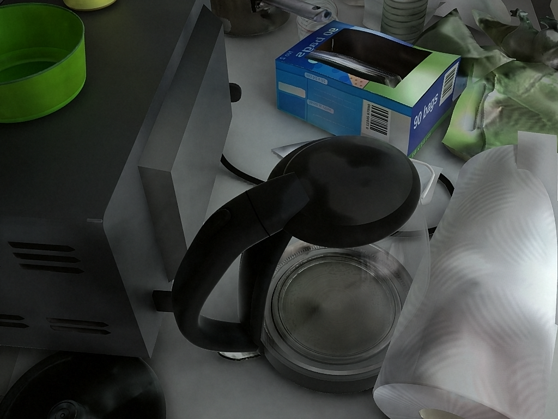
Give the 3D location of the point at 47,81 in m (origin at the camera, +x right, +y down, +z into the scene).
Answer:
(-0.174, -0.096, 0.447)

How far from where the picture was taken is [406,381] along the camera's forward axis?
423mm

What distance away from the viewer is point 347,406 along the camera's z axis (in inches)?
20.31

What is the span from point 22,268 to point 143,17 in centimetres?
27.3

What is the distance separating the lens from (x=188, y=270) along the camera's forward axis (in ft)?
1.463

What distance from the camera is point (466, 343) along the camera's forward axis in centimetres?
42.2

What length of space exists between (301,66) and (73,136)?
1.154 ft

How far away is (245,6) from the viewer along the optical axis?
0.884m

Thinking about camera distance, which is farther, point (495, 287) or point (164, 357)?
point (164, 357)

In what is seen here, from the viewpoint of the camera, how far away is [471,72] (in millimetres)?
758

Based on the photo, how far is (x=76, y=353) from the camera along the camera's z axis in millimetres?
540

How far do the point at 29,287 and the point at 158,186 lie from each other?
126 millimetres

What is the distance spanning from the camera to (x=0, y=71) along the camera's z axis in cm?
51.9

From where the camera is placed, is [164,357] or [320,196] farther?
[164,357]

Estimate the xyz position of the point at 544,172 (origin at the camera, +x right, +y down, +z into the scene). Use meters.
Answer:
(0.239, -0.034, 0.536)

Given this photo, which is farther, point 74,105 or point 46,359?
point 46,359

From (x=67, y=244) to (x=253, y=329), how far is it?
0.178 m
